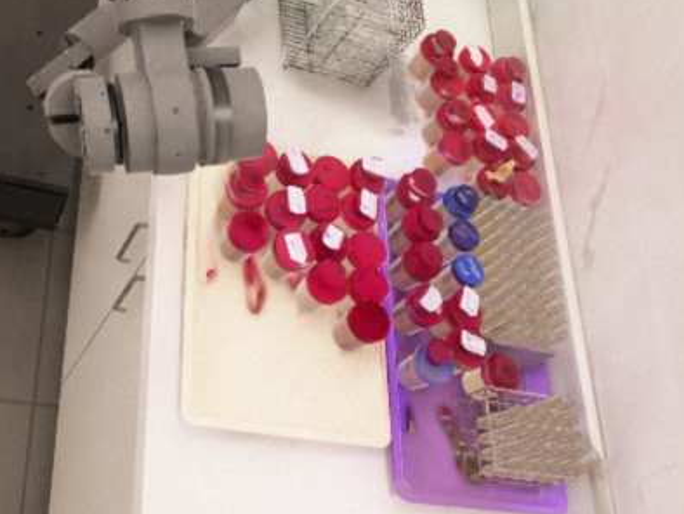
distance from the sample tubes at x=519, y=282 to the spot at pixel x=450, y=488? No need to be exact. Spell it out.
Eleven inches
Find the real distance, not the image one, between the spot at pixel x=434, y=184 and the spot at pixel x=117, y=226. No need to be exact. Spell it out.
Twenty-two inches
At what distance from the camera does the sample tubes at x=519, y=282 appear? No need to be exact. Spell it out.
Forty-two inches
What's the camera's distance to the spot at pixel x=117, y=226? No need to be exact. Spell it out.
Fifty-one inches
